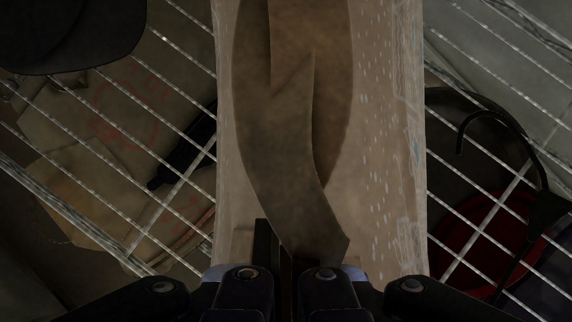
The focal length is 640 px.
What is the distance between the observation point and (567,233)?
0.732 meters

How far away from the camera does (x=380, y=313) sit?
0.138 meters

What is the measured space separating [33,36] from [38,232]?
3.818ft

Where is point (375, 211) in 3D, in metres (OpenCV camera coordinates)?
(0.045, 0.025, 0.321)

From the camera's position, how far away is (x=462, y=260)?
22.03 inches

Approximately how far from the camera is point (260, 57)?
0.143m

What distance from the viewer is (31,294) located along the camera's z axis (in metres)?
1.410

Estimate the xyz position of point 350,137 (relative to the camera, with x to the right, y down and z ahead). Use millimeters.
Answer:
(30, -11, 296)

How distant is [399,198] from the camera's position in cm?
36.9

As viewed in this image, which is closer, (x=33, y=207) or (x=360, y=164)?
(x=360, y=164)

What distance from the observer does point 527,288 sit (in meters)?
0.725

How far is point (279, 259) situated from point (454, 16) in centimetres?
119.0

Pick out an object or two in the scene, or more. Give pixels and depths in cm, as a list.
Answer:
- wire rack (6, 91): 86.8 cm
- black clothes hanger (546, 216): 54.9 cm

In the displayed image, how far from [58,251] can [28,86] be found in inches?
31.44

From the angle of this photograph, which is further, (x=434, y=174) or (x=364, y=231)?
(x=434, y=174)

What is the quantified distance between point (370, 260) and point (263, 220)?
129 mm

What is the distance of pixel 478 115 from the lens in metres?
0.563
